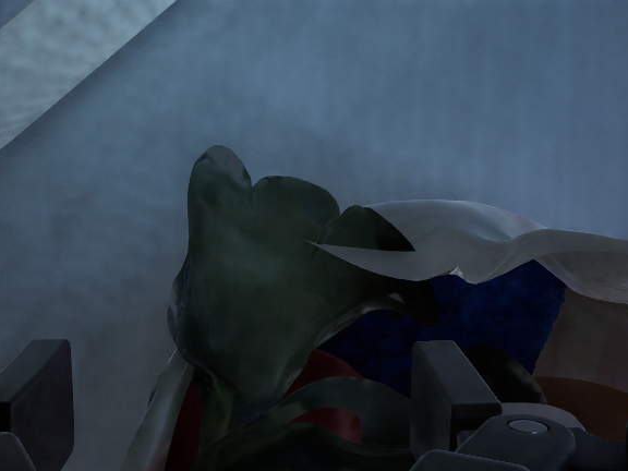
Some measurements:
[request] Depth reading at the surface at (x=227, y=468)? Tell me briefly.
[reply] That's 23.7cm.
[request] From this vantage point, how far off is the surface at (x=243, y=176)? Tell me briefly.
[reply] Roughly 23.7cm from the viewpoint.
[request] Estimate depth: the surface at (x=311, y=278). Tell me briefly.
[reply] Its depth is about 23.2cm.
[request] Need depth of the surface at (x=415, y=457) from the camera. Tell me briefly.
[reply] Its depth is about 16.0cm.
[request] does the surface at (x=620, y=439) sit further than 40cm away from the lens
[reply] No.
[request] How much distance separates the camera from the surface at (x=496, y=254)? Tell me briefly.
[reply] 21.4cm, roughly.
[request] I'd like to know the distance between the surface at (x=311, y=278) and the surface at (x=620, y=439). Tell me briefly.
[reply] ~9.7cm
